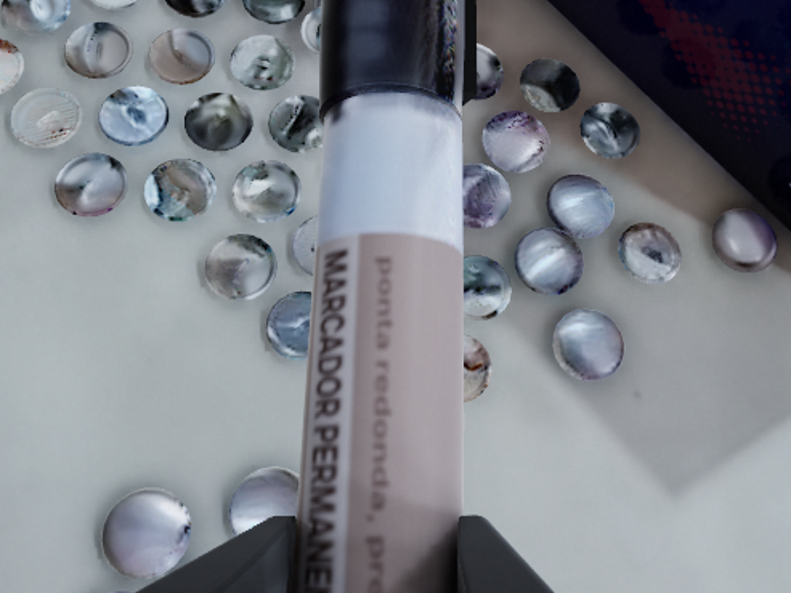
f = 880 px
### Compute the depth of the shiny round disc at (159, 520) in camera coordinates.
Seen from the camera, the shiny round disc at (159, 520) lies at a depth of 8.8 inches.

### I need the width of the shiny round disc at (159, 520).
The estimated width of the shiny round disc at (159, 520) is 0.9 inches.

